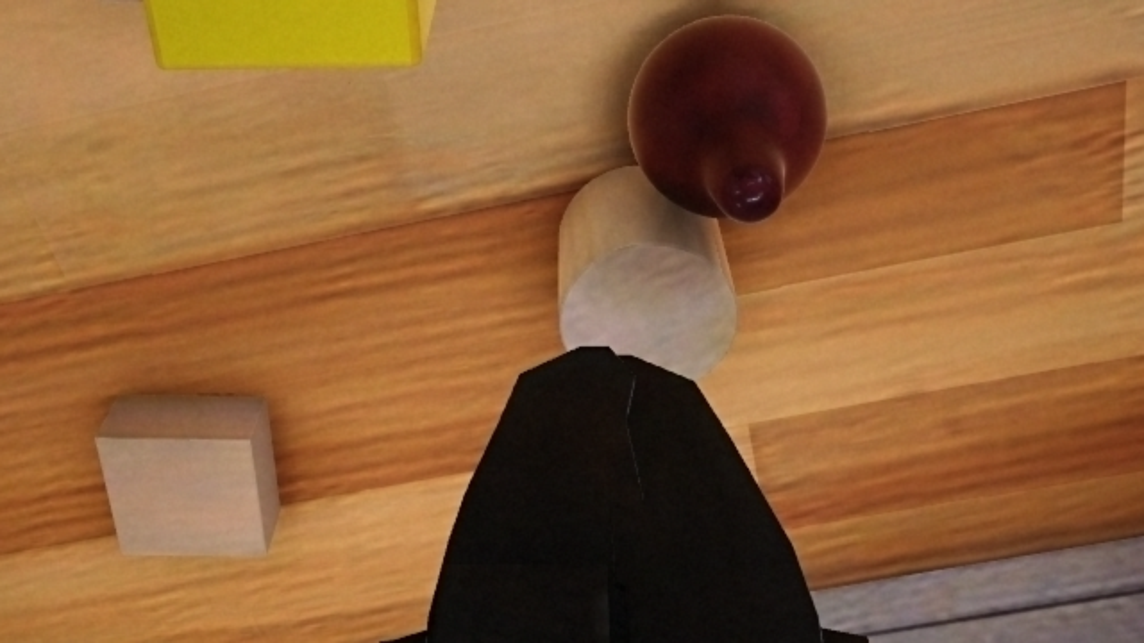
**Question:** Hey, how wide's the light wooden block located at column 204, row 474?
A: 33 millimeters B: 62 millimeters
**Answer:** A

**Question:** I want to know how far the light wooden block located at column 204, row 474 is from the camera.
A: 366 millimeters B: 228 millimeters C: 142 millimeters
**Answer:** B

